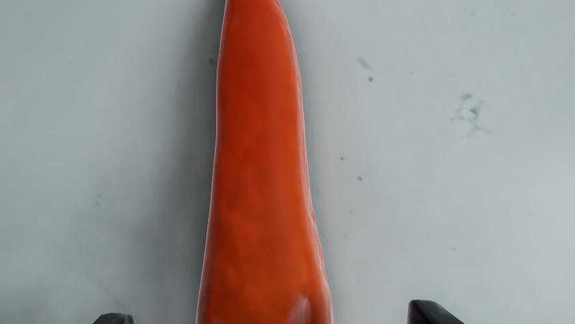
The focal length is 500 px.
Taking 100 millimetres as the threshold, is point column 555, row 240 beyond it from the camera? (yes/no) Yes.
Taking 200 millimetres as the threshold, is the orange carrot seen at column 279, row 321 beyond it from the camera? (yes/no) No.
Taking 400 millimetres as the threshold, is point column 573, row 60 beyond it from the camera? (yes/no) No.
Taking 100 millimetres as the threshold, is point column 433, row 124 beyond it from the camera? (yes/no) Yes.
